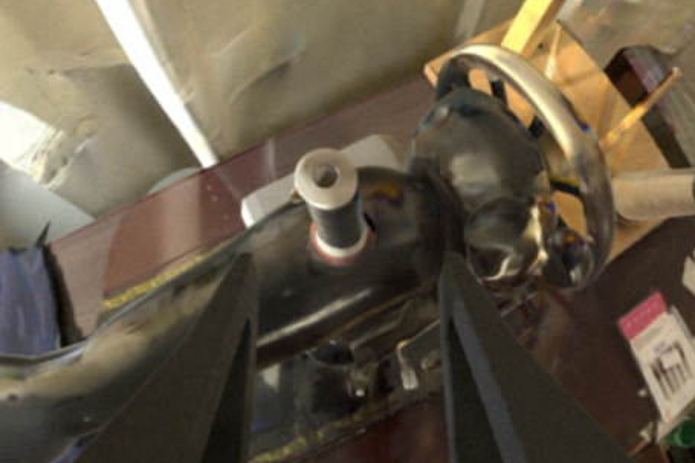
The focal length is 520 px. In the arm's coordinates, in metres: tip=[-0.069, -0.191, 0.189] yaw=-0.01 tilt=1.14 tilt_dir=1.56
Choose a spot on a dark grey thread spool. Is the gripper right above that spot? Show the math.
Dark grey thread spool: pixel (330, 193)
Where the gripper would land: (345, 308)
Error right in the picture ≈ -0.004 m
Error up in the picture ≈ 0.025 m
Picture right, in the arm's axes = (cos(yaw), sin(yaw)) = (cos(-0.01), sin(-0.01)) = (1.000, -0.010)
Picture up, in the arm's axes = (-sin(yaw), cos(yaw)) = (0.010, 1.000)
Move = error right * picture right + error up * picture up = -0.004 * (1.000, -0.010) + 0.025 * (0.010, 1.000) = (-0.004, 0.025) m
New position = tip + move = (-0.069, -0.191) + (-0.004, 0.025) = (-0.073, -0.166) m
Length of the move = sqrt((-0.004)^2 + 0.025^2) = 0.025 m
Lined up (within 0.02 m)? 0.025 >= 0.02, so no
